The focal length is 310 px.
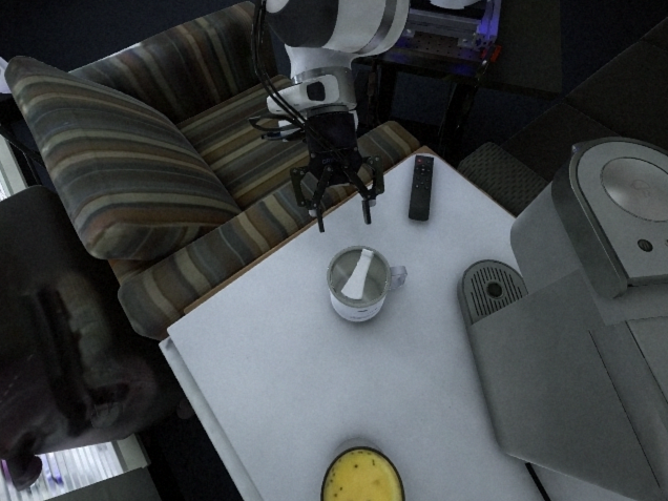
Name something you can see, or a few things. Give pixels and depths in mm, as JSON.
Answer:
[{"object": "candle jar", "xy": [347, 500], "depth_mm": 339}, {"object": "white mug", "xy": [366, 314], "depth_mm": 462}, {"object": "black remote control", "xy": [422, 180], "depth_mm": 603}, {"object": "gray coffee maker", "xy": [612, 356], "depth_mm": 228}]

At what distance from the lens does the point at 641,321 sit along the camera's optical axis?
211mm

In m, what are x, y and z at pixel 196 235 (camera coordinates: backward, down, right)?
(-0.649, -0.032, -0.282)

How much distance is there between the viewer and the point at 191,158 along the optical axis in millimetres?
812

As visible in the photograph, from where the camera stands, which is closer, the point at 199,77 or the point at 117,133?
the point at 117,133

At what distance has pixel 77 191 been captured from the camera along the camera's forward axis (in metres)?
0.557

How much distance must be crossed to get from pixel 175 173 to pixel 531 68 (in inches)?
33.51

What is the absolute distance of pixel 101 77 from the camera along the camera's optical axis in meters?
0.866

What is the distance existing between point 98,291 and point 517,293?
95.2 centimetres

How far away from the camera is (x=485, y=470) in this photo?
42.2cm

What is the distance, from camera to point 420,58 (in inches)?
27.90

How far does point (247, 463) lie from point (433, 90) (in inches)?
73.80

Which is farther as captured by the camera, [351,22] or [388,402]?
[388,402]

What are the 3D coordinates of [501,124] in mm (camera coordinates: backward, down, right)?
(-1583, -673, 894)

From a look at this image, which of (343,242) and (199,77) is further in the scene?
(199,77)

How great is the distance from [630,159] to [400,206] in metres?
0.365

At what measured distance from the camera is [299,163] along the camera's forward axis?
3.122 ft

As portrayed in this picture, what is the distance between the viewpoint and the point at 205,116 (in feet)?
3.469
